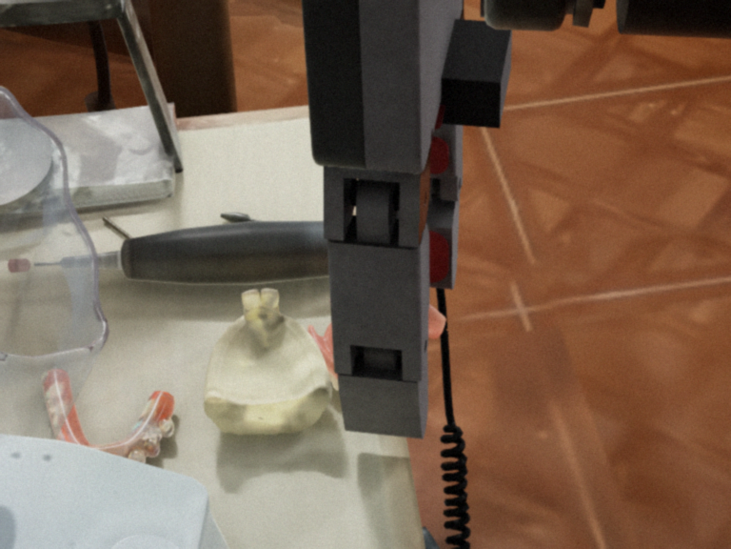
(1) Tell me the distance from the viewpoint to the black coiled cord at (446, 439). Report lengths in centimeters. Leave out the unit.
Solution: 89.9
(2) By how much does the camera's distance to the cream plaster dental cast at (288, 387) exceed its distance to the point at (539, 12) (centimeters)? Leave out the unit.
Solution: 40.9
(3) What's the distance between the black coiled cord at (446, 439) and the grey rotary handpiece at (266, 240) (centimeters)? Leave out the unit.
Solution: 14.5
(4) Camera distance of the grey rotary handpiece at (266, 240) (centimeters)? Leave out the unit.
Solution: 84.3
